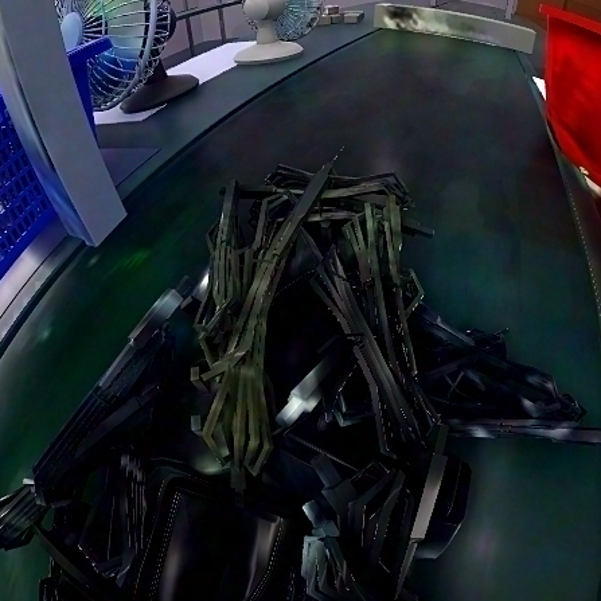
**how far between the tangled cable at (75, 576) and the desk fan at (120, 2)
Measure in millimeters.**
555 mm

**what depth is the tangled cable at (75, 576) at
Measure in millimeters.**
80 mm

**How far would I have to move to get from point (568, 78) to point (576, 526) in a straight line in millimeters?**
375 mm

